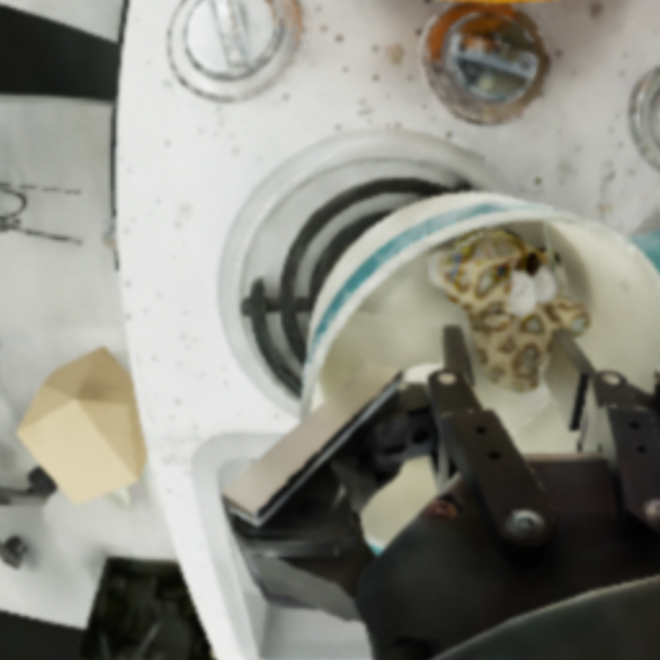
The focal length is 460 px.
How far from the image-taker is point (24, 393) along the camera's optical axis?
2.814 ft

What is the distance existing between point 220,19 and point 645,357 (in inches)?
7.35

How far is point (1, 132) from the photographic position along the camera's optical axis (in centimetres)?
65.2

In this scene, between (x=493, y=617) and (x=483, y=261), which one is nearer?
(x=493, y=617)

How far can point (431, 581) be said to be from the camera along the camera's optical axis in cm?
6.4

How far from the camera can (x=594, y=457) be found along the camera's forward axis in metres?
0.088

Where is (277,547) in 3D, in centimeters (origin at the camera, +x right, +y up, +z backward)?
(-1.1, -3.9, -7.8)

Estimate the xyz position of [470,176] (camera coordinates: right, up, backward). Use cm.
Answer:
(5.0, 5.8, -15.9)

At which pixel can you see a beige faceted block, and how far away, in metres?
[78,447], 0.694 metres

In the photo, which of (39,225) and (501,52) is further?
(39,225)

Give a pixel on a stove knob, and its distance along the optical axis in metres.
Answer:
(248, 24), 0.138 metres

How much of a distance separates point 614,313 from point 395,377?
0.097 m

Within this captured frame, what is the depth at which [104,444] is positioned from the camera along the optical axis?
2.269 ft

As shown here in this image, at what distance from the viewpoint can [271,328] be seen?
189 millimetres

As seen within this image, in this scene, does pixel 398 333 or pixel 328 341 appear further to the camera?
pixel 398 333

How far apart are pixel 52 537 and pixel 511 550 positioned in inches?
53.66

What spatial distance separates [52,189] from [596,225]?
84.8cm

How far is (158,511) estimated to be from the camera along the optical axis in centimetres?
98.8

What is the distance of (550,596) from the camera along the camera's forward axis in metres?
0.057
